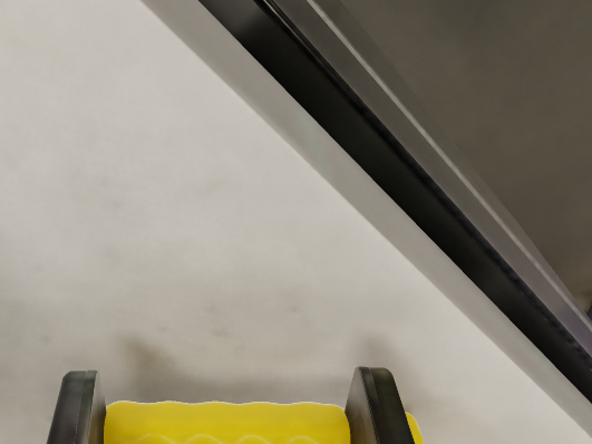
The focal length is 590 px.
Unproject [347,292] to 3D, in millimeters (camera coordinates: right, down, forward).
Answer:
(11, 15, 135)

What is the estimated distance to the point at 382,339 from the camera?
14.6cm

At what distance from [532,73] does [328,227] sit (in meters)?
1.09

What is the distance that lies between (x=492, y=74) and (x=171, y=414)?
107.9 centimetres

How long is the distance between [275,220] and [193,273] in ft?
0.07

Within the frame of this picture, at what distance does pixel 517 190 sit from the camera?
4.155 feet

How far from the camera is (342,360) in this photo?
0.490ft

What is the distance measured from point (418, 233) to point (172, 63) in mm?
87

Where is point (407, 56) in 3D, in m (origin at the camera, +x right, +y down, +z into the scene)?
(0.188, -0.286, 1.046)

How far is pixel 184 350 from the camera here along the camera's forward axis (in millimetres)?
141

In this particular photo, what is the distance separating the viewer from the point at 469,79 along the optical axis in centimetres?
109.2

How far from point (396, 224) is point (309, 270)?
2.7cm

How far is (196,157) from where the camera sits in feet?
0.35

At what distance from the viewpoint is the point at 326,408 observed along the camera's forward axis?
12.8cm

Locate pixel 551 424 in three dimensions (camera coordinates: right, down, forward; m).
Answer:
(0.067, 0.054, 0.176)

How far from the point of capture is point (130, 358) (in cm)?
14.0

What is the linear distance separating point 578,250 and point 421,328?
1374 mm

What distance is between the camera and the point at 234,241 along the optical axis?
121mm
